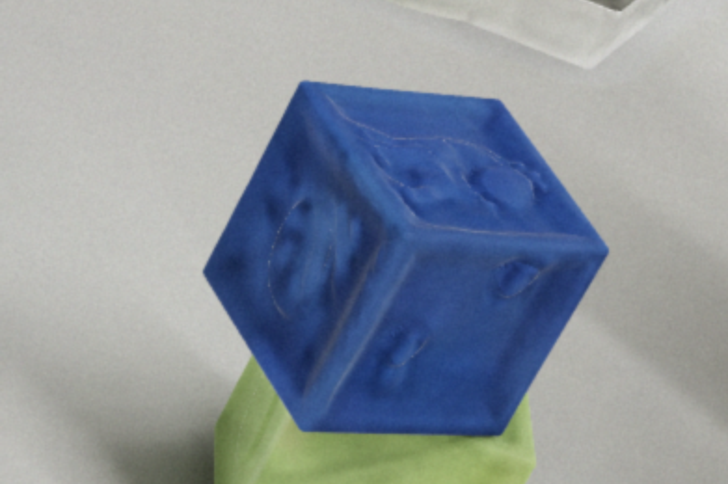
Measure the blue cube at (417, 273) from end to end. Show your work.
Physical size ≈ 7.3 cm
Edges: (247, 185), (554, 345)
Apparent size = sqrt((554 - 247)^2 + (345 - 185)^2) = 346 px
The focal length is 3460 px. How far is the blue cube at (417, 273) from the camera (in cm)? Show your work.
Distance from the camera = focal length * physical size / apparent size = 3460 * 7.3 / 346 = 73.0 cm
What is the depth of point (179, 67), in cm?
92.9
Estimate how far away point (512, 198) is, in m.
0.725
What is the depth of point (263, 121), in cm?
92.7
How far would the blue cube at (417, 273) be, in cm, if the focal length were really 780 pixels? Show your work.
Distance from the camera = focal length * physical size / apparent size = 780 * 7.3 / 346 = 16.5 cm
